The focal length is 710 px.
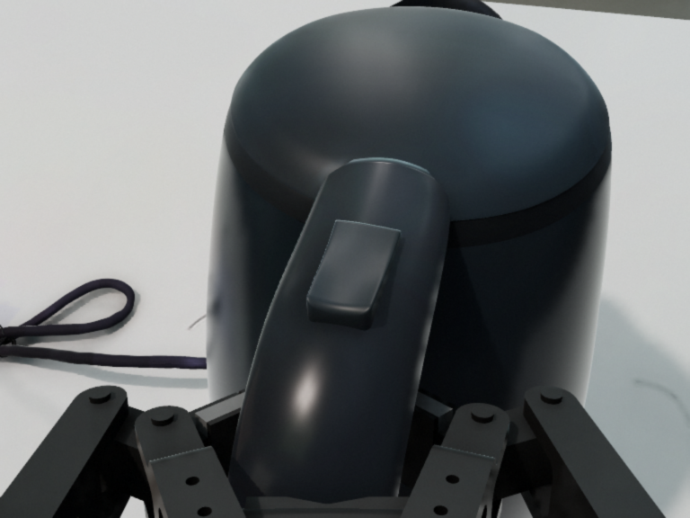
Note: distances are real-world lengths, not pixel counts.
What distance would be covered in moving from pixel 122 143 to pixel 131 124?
0.100 ft

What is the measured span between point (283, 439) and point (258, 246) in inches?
2.90

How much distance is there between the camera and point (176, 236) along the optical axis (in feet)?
1.861

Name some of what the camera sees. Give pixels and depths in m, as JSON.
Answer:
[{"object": "black power cord", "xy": [20, 350], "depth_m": 0.463}]

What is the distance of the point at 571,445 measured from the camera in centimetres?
14.8

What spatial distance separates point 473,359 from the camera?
19.5 cm

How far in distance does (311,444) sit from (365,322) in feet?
0.087

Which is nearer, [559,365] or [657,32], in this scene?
[559,365]

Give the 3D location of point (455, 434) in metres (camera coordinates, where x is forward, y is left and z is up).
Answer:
(0.151, -0.024, -0.037)

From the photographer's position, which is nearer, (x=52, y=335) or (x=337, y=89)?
(x=337, y=89)

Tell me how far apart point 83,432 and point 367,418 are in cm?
6.2

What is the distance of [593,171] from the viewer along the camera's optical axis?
0.640 ft

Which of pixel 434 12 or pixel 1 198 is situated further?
pixel 1 198

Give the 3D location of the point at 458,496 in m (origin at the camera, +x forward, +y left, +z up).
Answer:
(0.125, -0.020, -0.042)

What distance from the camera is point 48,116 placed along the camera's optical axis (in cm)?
69.7

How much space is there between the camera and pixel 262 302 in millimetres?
206

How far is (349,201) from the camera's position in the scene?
0.172 metres

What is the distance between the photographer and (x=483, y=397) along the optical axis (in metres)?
0.203
